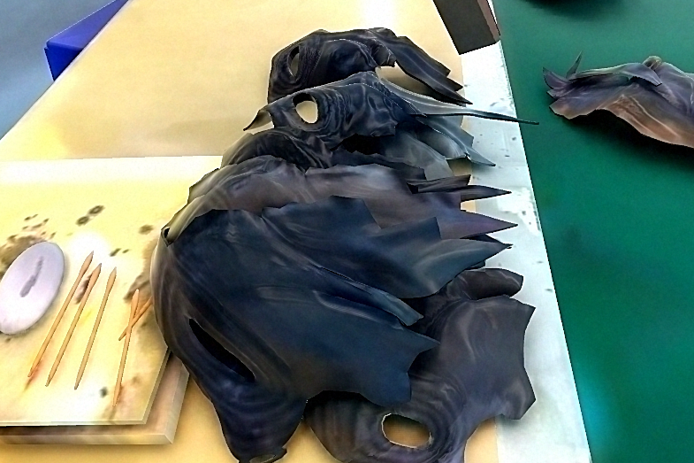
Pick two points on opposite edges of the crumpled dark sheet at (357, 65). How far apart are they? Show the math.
Actual size ≈ 13.3 cm
Endpoints: (271, 65), (444, 65)
Size in pixels = 444 - 271 = 173 px
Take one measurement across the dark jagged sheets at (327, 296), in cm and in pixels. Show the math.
Actual size ≈ 12.3 cm
Endpoints: (183, 361), (456, 239)
Size in pixels = sqrt((456 - 183)^2 + (361 - 239)^2) = 299 px
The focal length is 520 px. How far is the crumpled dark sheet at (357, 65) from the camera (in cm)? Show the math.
Distance = focal length * actual size / size in pixels = 520 * 13.3 / 173 = 40.0 cm
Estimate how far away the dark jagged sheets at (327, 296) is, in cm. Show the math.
Distance = focal length * actual size / size in pixels = 520 * 12.3 / 299 = 21.4 cm
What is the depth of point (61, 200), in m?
0.29
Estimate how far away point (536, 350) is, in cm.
23.7
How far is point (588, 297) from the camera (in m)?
0.26
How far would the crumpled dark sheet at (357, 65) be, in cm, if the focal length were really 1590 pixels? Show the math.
Distance = focal length * actual size / size in pixels = 1590 * 13.3 / 173 = 122.2 cm
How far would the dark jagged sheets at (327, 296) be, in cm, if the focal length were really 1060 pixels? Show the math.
Distance = focal length * actual size / size in pixels = 1060 * 12.3 / 299 = 43.6 cm
